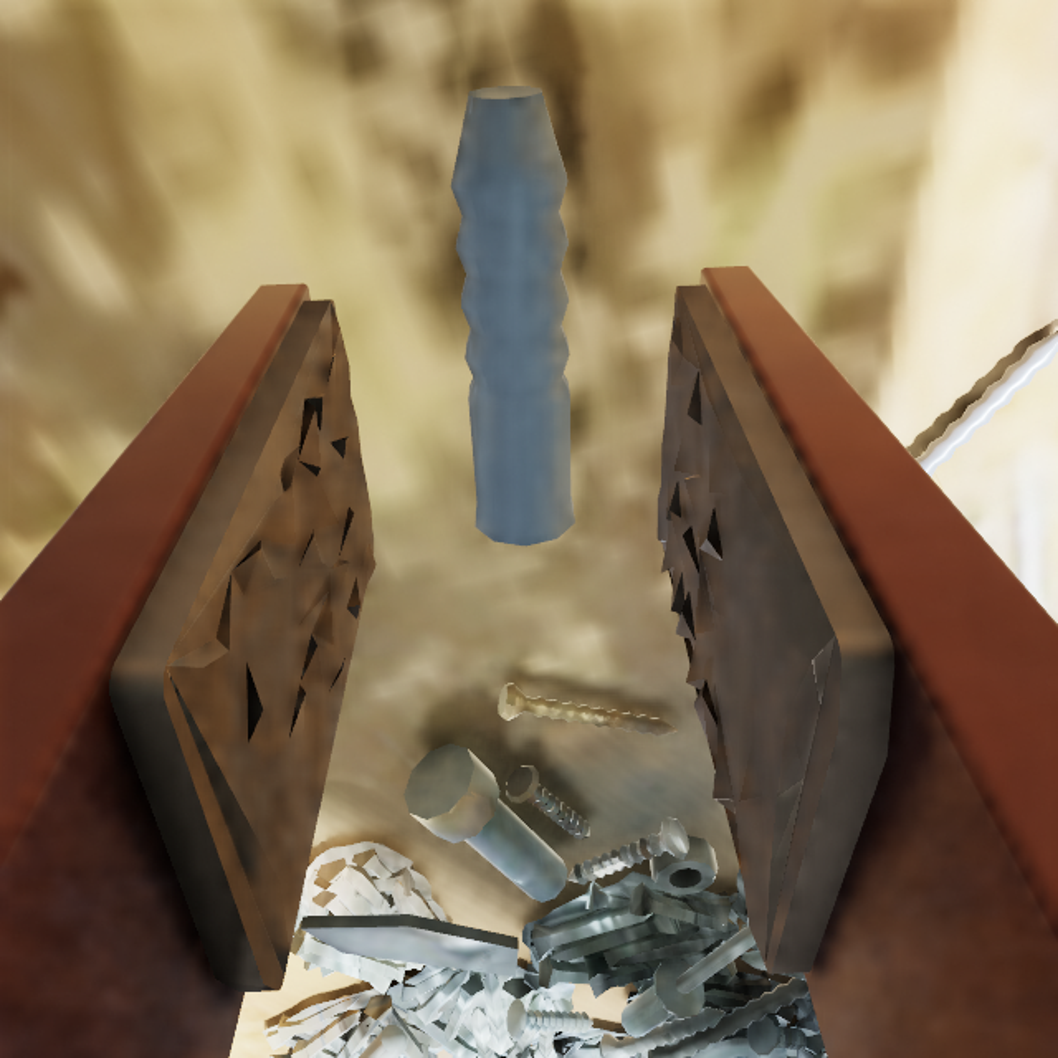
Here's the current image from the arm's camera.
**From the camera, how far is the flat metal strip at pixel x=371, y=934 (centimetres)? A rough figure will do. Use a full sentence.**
From the lens, the flat metal strip at pixel x=371, y=934 is about 13 cm away.

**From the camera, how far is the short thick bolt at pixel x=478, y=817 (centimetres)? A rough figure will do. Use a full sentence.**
From the lens, the short thick bolt at pixel x=478, y=817 is about 11 cm away.

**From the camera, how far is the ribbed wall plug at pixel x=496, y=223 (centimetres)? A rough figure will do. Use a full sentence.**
From the lens, the ribbed wall plug at pixel x=496, y=223 is about 7 cm away.

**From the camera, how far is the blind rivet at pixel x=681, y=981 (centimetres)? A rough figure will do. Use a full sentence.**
From the lens, the blind rivet at pixel x=681, y=981 is about 14 cm away.

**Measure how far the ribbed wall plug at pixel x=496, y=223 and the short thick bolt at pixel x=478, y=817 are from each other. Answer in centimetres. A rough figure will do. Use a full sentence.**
The vector from the ribbed wall plug at pixel x=496, y=223 to the short thick bolt at pixel x=478, y=817 has a length of 8 cm.

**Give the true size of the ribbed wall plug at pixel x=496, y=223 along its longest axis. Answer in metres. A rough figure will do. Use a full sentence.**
A ruler laid along the ribbed wall plug at pixel x=496, y=223 would read about 0.04 m.

